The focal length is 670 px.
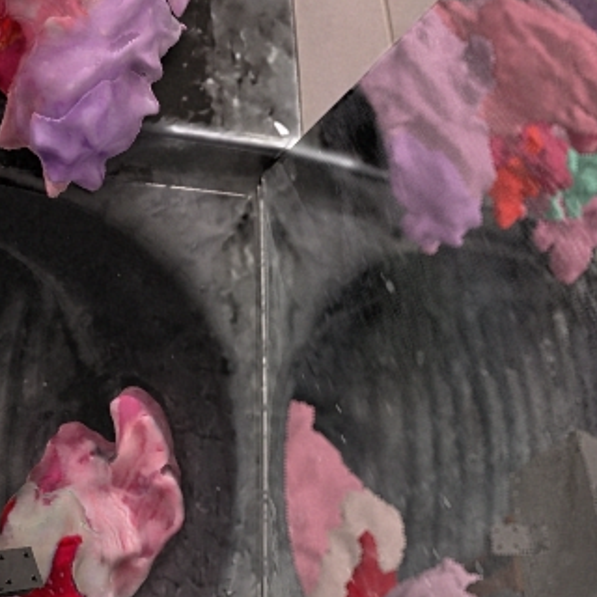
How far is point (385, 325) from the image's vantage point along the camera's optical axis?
386mm

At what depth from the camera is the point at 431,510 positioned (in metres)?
0.328

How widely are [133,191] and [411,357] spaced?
28.2 centimetres

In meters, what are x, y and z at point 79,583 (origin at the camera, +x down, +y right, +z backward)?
(0.236, -0.171, -0.495)

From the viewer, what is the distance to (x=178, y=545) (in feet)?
1.743

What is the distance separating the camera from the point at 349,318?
0.422m

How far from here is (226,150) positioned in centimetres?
55.8

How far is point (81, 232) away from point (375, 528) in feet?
1.095

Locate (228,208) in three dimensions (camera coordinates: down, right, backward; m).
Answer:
(-0.075, -0.058, -0.554)

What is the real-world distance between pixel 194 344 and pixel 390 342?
211mm

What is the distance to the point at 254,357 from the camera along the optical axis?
528 mm

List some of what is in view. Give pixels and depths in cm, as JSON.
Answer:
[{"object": "purple garment", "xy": [103, 34], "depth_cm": 45.0}]

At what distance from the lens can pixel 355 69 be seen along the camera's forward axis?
1.602ft

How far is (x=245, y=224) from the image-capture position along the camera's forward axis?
0.556 metres
